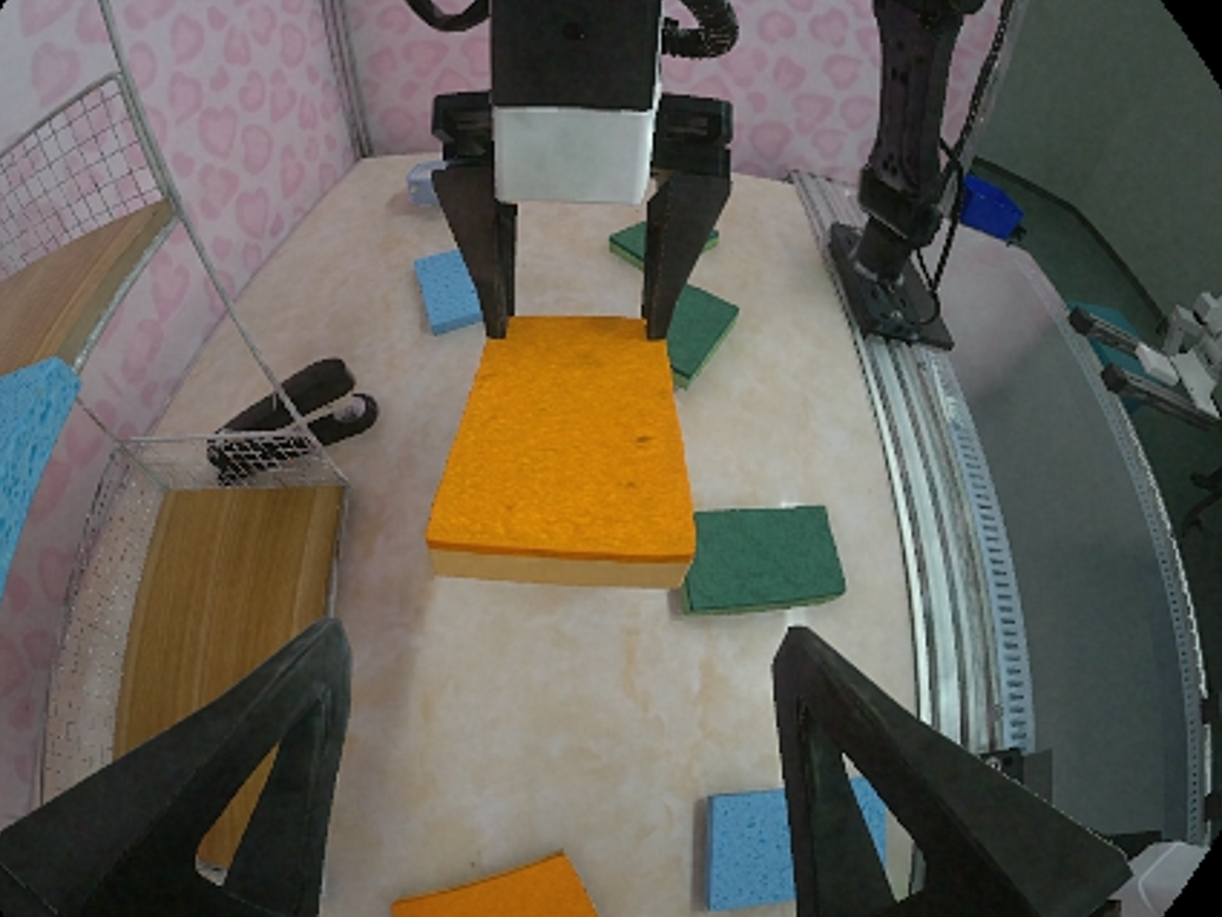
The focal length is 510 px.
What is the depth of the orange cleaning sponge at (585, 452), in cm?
14.3
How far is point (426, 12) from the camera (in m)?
0.139
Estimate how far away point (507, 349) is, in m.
0.178
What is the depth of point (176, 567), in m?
0.304
